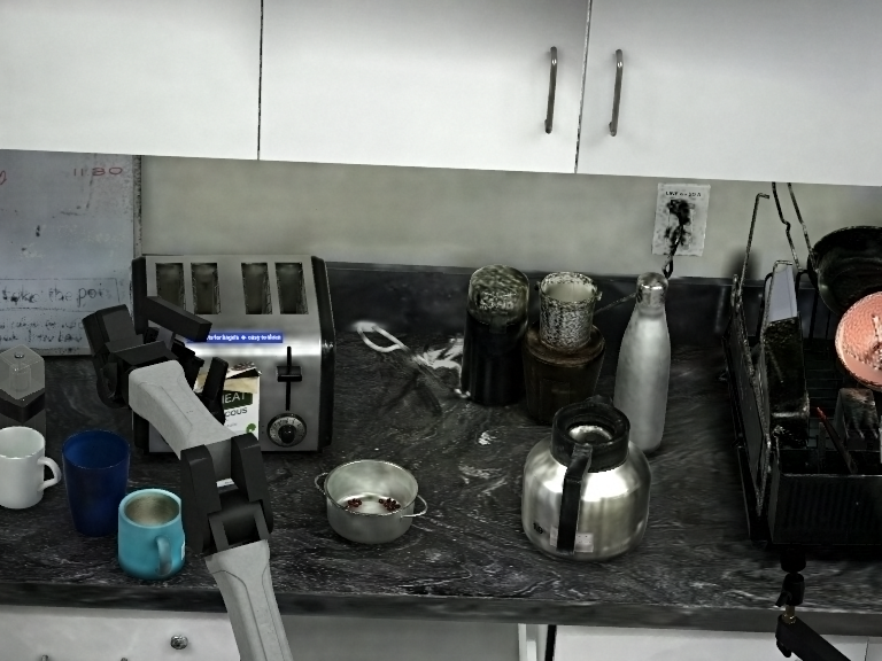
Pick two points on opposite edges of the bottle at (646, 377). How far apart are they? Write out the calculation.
Actual size: about 6.8 cm
Edges: (616, 374), (668, 380)
Apparent size = sqrt((668 - 616)^2 + (380 - 374)^2) = 52 px
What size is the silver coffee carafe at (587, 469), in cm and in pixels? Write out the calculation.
Actual size: about 21.6 cm
Edges: (580, 562), (593, 395)
Apparent size = sqrt((593 - 580)^2 + (562 - 395)^2) = 168 px
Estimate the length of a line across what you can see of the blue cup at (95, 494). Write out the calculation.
Actual size: about 13.7 cm
Edges: (95, 429), (95, 536)
Apparent size = 536 - 429 = 107 px
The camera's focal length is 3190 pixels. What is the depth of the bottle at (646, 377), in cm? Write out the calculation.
Depth = focal length * actual size / apparent size = 3190 * 6.8 / 52 = 417.2 cm
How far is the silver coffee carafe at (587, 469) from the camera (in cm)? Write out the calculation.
Depth = focal length * actual size / apparent size = 3190 * 21.6 / 168 = 410.1 cm
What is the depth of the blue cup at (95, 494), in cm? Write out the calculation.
Depth = focal length * actual size / apparent size = 3190 * 13.7 / 107 = 408.4 cm
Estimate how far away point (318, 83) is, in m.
3.92
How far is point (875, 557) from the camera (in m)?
4.12
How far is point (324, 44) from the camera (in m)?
3.89
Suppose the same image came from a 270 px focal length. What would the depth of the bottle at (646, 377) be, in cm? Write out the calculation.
Depth = focal length * actual size / apparent size = 270 * 6.8 / 52 = 35.3 cm
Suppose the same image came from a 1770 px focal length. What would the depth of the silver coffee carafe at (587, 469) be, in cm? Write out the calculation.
Depth = focal length * actual size / apparent size = 1770 * 21.6 / 168 = 227.6 cm
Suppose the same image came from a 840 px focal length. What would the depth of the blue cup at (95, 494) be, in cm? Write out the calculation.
Depth = focal length * actual size / apparent size = 840 * 13.7 / 107 = 107.6 cm
